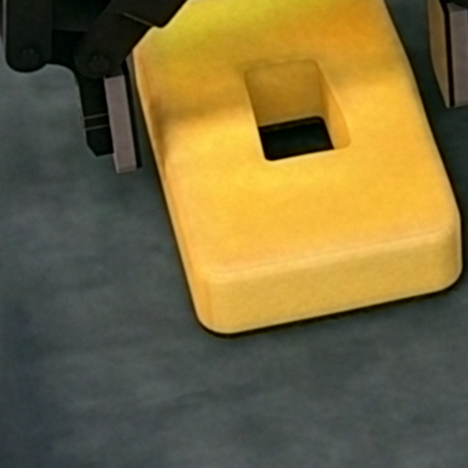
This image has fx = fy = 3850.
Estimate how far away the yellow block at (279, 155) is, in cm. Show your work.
Physical size ~ 7.4 cm
Opposite edges: (162, 186), (425, 117)
Apparent size = sqrt((425 - 162)**2 + (186 - 117)**2) = 272 px
Distance = focal length * physical size / apparent size = 3850 * 7.4 / 272 = 104.7 cm
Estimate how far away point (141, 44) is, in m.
1.076
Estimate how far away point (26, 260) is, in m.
1.048
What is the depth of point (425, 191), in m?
1.029
